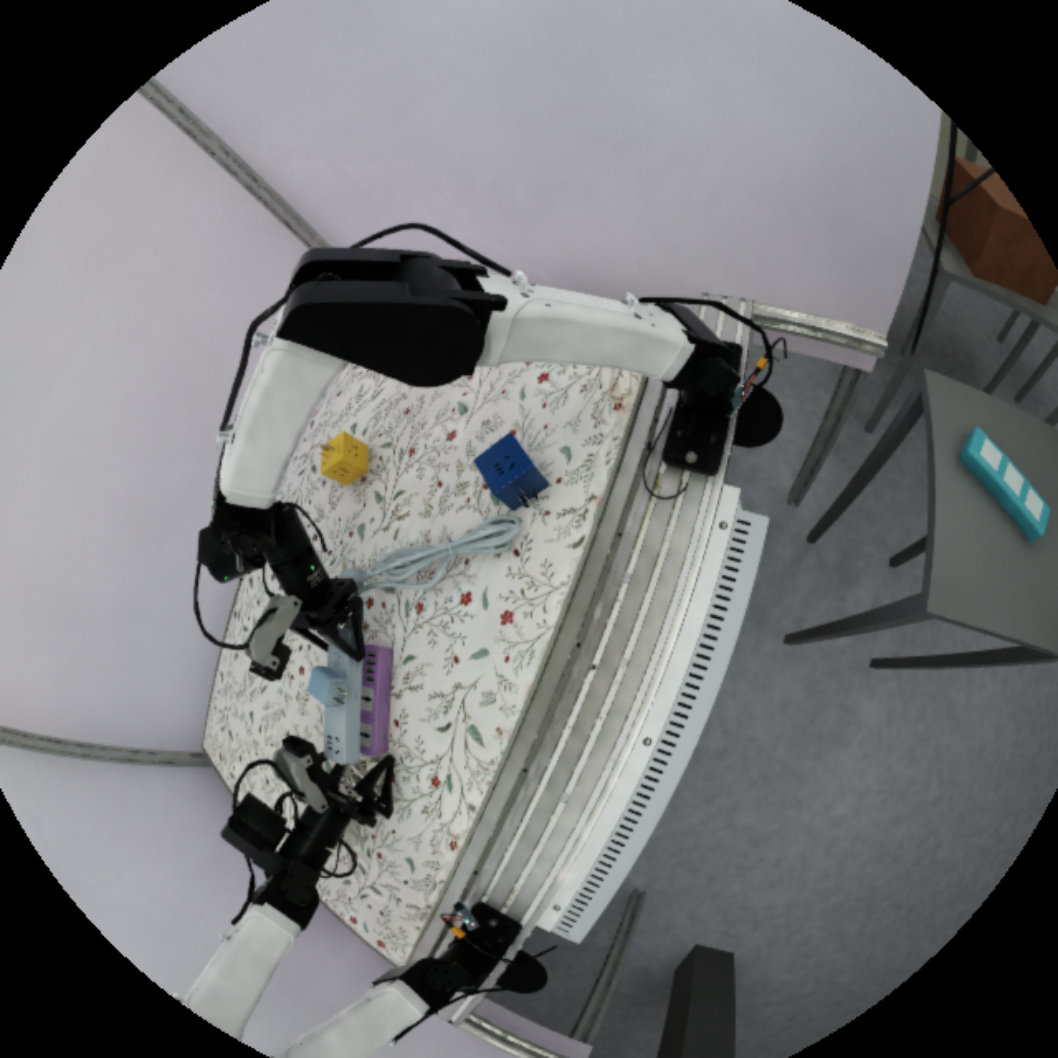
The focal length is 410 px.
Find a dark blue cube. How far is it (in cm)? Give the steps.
Location: (506, 483)
Edge pixels: (489, 490), (533, 459)
Apparent size = sqrt((533 - 489)^2 + (490 - 459)^2) = 54 px
Physical size ≈ 6.2 cm
Distance = focal length * physical size / apparent size = 410 * 6.2 / 54 = 47.1 cm
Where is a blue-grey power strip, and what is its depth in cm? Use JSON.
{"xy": [349, 738], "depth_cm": 41.0}
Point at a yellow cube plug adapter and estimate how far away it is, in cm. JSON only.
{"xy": [341, 462], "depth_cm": 59.6}
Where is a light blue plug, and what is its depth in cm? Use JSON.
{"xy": [321, 676], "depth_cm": 40.6}
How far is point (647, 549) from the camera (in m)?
0.44
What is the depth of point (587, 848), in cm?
35.1
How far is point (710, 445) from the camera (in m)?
0.43
